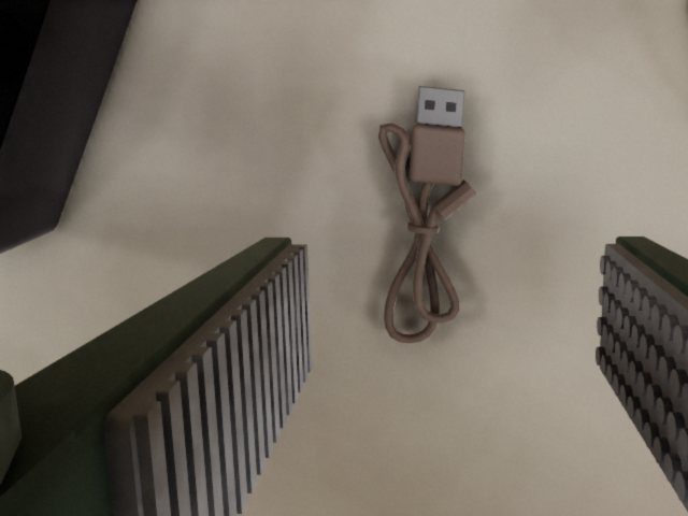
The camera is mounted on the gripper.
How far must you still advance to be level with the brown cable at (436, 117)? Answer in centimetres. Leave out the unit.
6.9
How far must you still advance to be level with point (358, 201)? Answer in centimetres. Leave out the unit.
7.6
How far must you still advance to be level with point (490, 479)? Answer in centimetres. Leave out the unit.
7.6
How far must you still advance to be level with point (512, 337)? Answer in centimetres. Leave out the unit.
7.6
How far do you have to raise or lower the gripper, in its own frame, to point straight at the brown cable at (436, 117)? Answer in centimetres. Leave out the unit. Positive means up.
3.0
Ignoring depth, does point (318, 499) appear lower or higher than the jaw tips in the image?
Lower.
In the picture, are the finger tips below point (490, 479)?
No.
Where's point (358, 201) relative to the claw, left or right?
left
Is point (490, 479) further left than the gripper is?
No.
